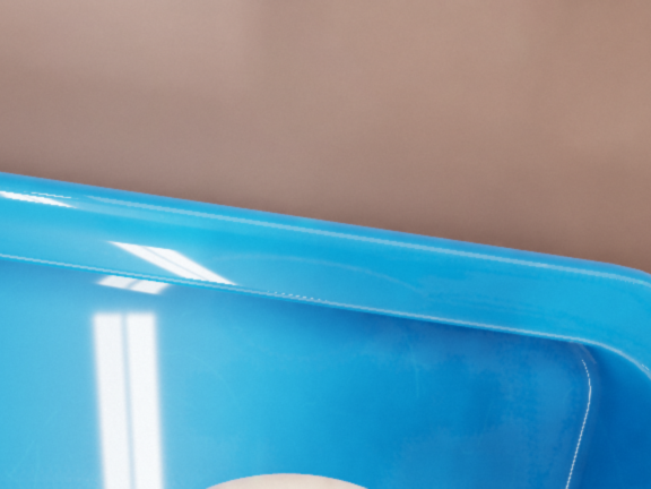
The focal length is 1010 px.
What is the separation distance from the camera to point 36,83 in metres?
0.238

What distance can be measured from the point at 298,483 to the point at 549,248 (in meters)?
0.115

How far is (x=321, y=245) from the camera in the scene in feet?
0.695

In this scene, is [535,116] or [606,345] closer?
[606,345]

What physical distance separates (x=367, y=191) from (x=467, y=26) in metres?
0.045

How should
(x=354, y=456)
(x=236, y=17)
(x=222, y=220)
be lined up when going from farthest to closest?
(x=354, y=456) > (x=236, y=17) > (x=222, y=220)

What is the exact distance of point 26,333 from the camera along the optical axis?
25.4cm

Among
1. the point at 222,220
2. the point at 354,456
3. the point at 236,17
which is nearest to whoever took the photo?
the point at 222,220

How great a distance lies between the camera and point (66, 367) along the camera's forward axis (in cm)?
25.7

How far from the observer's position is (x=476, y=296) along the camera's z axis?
0.216 metres

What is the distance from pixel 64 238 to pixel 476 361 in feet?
0.354

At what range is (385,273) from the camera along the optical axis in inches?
8.42

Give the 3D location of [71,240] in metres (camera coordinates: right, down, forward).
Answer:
(-0.053, -0.001, 0.211)

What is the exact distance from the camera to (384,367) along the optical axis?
0.845 feet

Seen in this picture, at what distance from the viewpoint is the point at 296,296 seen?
0.216 m

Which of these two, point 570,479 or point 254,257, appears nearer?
point 254,257

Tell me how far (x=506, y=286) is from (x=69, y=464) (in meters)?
0.127

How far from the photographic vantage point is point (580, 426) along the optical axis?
26.3cm

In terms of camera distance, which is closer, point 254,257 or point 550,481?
point 254,257

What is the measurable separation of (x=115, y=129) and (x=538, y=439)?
13.3 cm

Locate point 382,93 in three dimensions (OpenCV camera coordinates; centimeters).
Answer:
(1.3, -3.6, 23.9)

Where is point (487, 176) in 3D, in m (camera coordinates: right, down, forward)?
(0.039, -0.017, 0.246)
